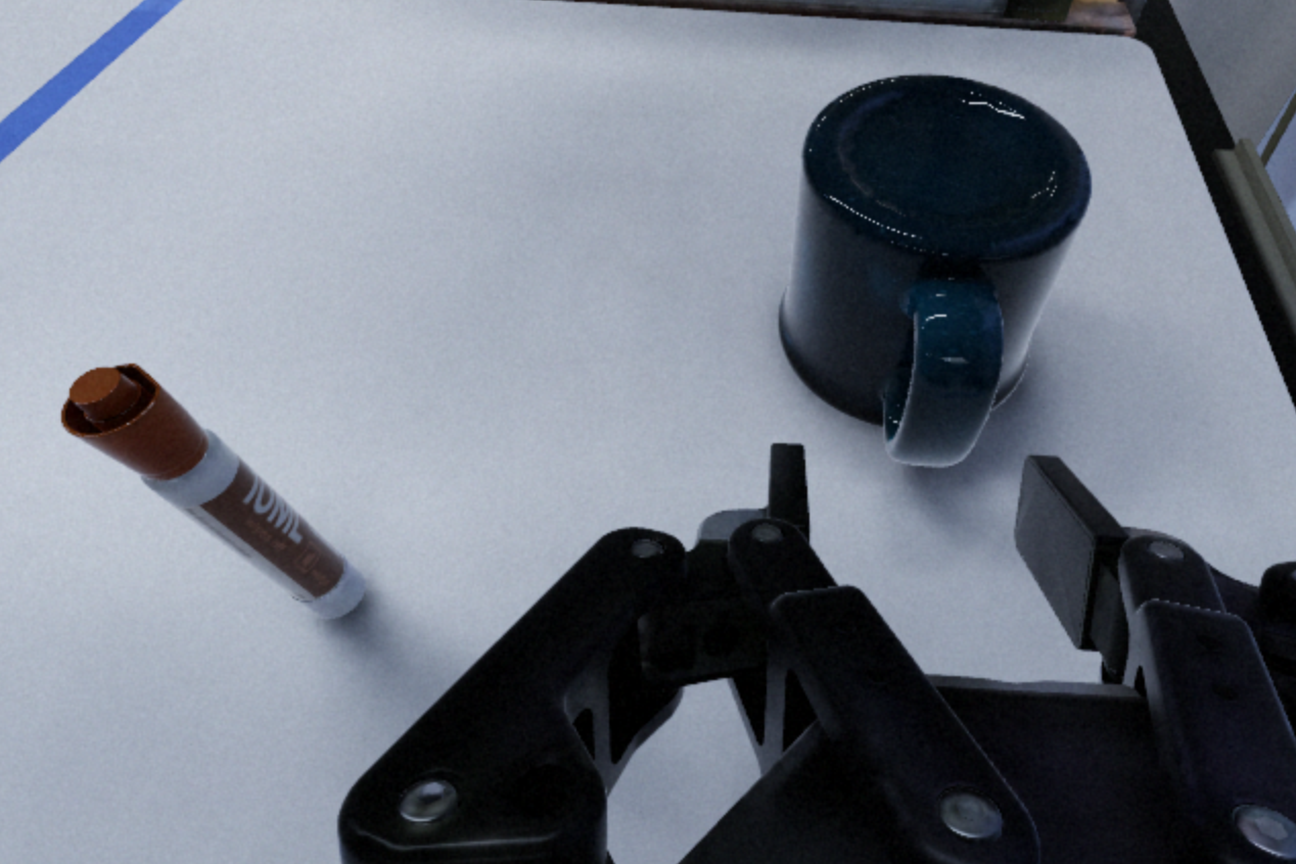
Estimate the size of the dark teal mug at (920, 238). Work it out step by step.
Actual size ≈ 13.0 cm
Endpoints: (852, 416), (981, 81)
Apparent size = sqrt((981 - 852)^2 + (416 - 81)^2) = 359 px
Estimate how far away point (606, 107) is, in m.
0.418
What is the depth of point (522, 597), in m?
0.252
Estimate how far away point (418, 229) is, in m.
0.358
